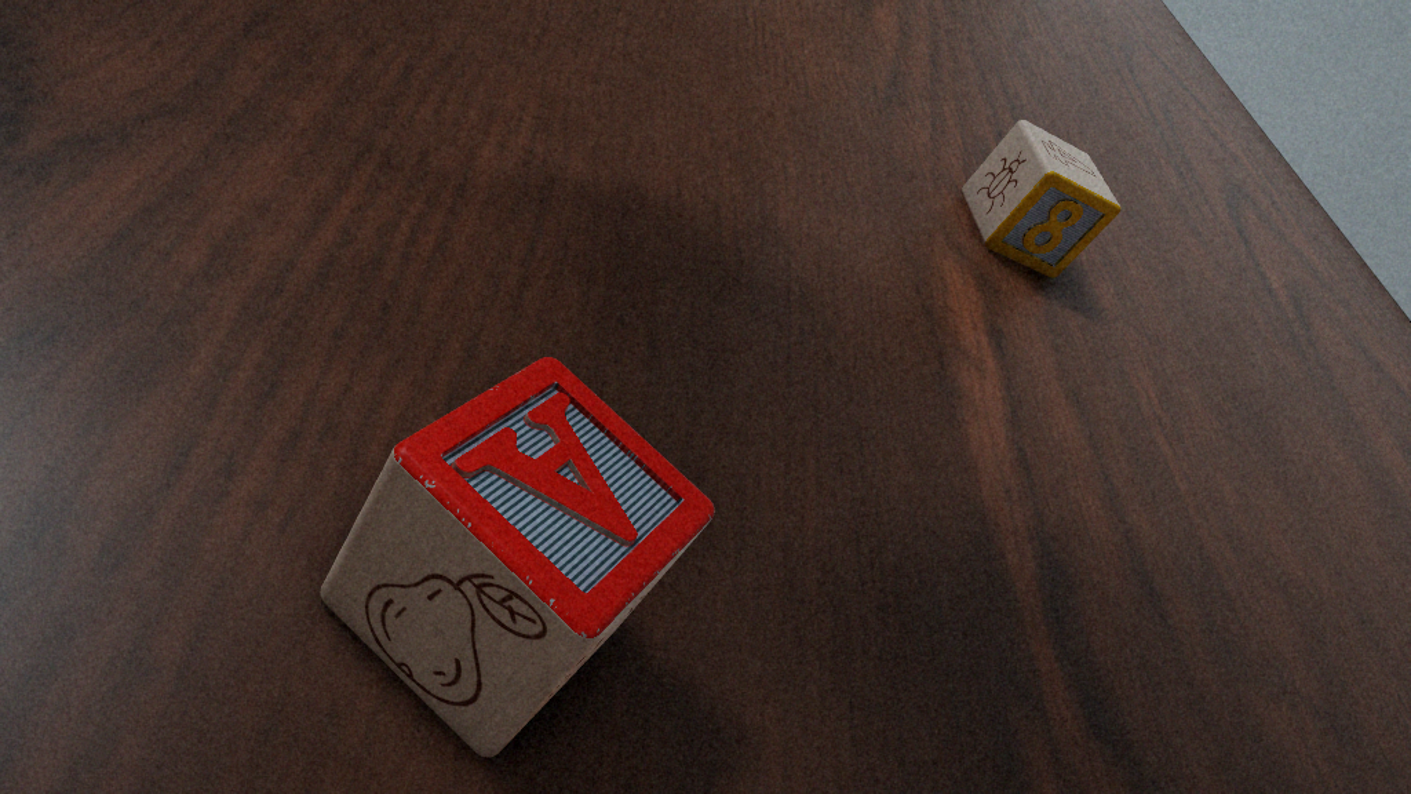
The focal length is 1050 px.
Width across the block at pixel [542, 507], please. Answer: 4.1 centimeters
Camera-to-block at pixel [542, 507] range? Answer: The block at pixel [542, 507] sits about 11.9 centimeters away.
